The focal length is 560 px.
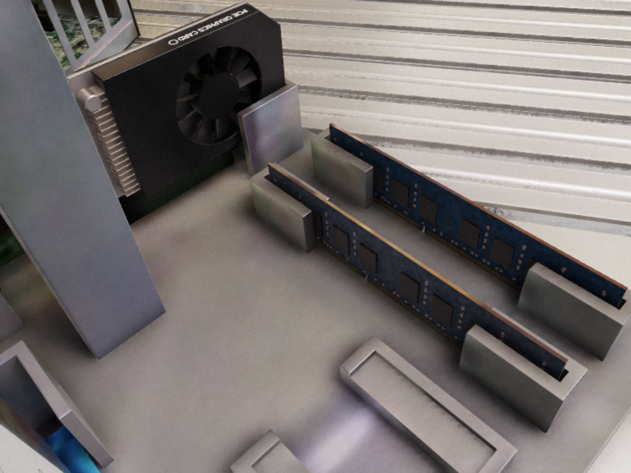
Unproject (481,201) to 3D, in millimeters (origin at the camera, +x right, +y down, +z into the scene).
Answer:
(77, -16, 263)

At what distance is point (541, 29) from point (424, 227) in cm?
20.3

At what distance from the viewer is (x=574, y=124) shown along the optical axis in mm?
296

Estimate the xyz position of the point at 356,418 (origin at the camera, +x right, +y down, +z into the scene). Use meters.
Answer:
(0.013, 0.060, 0.187)

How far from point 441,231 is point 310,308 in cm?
6.3

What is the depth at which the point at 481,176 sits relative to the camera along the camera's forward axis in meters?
0.275

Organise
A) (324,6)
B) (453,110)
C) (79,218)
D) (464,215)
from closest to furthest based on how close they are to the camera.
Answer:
(79,218)
(464,215)
(453,110)
(324,6)

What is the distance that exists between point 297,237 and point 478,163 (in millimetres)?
106

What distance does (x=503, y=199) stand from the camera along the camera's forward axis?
26.2cm

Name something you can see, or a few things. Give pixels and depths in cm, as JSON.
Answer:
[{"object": "ram", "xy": [349, 238], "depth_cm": 21.6}]

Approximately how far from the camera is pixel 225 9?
22.6cm

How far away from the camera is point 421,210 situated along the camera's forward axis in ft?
0.760

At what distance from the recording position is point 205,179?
27.4 cm

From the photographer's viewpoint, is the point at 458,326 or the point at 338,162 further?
the point at 338,162

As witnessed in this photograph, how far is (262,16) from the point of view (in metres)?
0.229

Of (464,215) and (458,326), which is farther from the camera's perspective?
(464,215)

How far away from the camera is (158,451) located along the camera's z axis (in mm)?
184

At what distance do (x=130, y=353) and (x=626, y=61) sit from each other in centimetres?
31.9
